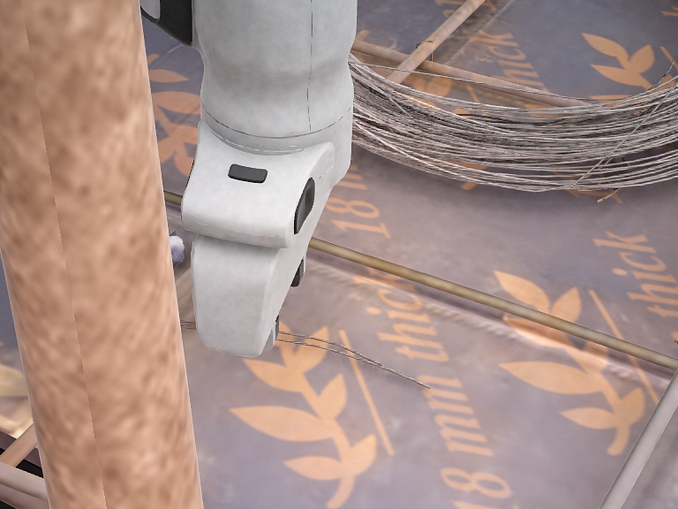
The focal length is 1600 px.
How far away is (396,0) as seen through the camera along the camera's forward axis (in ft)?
4.551

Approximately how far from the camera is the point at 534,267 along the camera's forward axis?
1.116m

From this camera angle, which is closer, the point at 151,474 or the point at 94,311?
the point at 94,311

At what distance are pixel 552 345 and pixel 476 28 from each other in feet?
1.295

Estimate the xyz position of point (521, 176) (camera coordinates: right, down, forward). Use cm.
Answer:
(13.1, -5.6, 115.2)

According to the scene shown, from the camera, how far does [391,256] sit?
3.670 feet

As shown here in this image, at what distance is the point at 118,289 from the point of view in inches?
17.79

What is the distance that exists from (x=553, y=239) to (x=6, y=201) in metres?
0.742

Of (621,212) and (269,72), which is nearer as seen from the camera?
(269,72)

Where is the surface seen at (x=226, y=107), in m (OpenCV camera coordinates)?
(-0.062, -0.081, 0.887)

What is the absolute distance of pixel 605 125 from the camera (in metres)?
1.180

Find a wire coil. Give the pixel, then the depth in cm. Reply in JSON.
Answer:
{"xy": [388, 110], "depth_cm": 117.0}

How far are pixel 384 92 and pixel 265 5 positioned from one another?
361 millimetres

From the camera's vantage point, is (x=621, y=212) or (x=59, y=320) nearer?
(x=59, y=320)

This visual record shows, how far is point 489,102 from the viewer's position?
1.272 metres

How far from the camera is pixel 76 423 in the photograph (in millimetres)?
474

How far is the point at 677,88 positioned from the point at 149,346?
0.813 meters

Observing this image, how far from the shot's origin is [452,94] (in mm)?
1279
